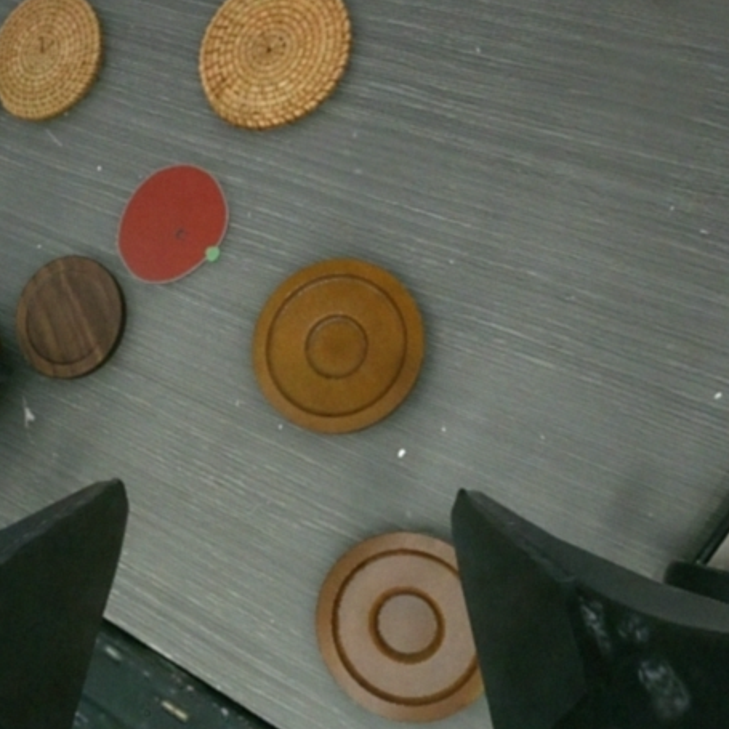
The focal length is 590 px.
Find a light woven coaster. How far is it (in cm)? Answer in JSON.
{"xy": [276, 72], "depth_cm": 39.2}
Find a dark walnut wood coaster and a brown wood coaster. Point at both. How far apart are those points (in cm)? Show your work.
Dark walnut wood coaster: at (50, 319), depth ≈ 42.8 cm
Brown wood coaster: at (330, 313), depth ≈ 37.1 cm
Gap across the image ≈ 20.3 cm
Depth gap = 42.8 − 37.1 = 5.7 cm
Straight-line distance = √(gap across the image² + depth gap²) = √(20.3² + 5.7²) = 21.1 cm
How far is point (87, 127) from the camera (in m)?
0.438
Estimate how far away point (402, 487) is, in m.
0.361
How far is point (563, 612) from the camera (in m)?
0.089
